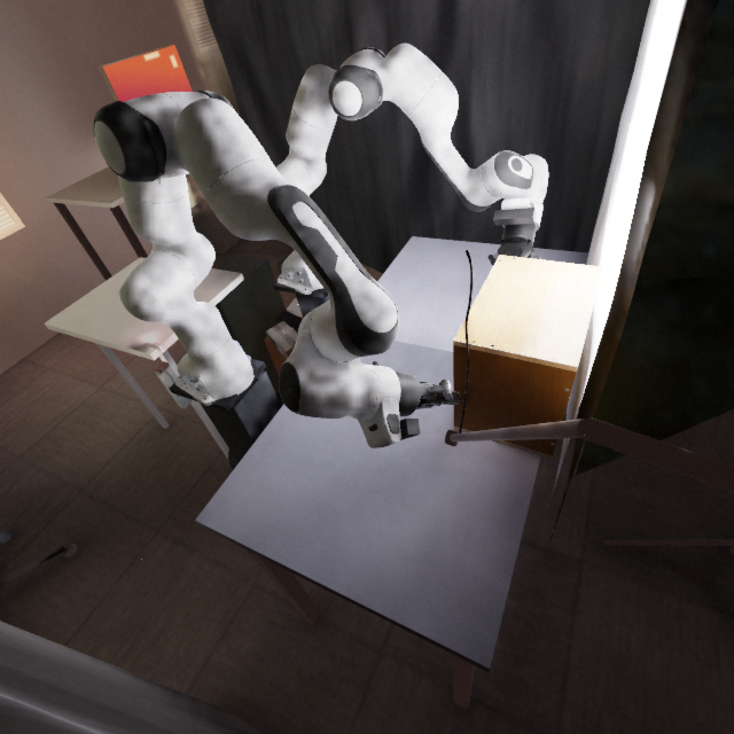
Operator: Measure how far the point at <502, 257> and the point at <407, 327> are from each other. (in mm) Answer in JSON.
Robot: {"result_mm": 361}
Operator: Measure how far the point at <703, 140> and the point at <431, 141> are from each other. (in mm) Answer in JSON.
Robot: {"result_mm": 529}
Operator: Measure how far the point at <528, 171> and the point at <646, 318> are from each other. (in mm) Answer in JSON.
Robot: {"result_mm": 429}
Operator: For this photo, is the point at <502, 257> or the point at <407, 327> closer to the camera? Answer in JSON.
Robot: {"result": "point at <502, 257>"}
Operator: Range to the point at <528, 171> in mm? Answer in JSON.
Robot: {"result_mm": 994}
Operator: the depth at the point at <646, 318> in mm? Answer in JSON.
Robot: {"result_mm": 916}
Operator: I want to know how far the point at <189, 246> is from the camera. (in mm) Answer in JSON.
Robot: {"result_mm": 857}
